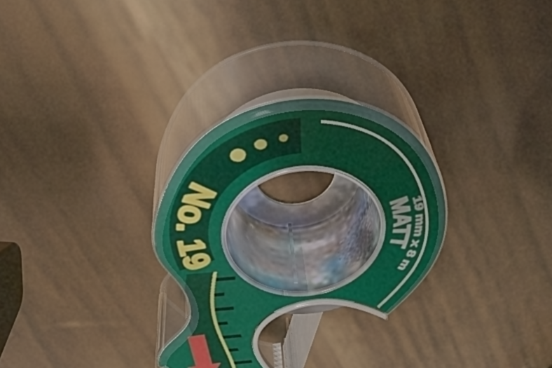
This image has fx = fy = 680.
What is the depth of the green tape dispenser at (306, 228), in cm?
12.7
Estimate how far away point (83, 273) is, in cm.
15.8
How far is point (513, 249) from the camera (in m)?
0.165
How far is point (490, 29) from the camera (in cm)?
13.5
